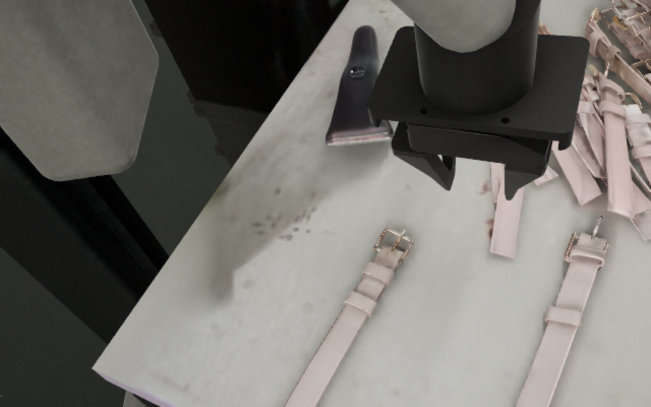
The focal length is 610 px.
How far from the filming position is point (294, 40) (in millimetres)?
1079

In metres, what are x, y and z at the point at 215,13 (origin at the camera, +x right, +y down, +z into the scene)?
(-0.199, -0.341, 1.092)

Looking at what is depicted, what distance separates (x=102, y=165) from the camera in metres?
0.527

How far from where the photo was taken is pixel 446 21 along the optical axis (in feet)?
0.810

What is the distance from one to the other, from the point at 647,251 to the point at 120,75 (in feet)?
1.466

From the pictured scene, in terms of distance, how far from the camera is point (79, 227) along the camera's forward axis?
670 millimetres

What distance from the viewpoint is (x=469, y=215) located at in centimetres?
48.8

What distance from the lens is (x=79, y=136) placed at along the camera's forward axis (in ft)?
1.637

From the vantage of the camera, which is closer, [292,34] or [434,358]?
[434,358]

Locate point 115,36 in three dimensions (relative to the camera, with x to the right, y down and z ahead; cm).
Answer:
(-18.4, -14.6, 53.1)

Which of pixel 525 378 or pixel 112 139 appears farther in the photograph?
pixel 112 139

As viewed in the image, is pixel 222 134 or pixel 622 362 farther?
pixel 222 134

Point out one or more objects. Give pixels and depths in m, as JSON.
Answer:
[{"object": "pink buckle strap", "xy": [303, 389], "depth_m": 0.418}]

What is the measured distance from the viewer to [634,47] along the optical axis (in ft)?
1.822

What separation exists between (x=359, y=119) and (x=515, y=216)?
149 millimetres

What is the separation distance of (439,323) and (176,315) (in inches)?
8.13

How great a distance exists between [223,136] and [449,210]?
0.996 m

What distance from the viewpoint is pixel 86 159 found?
0.520 m
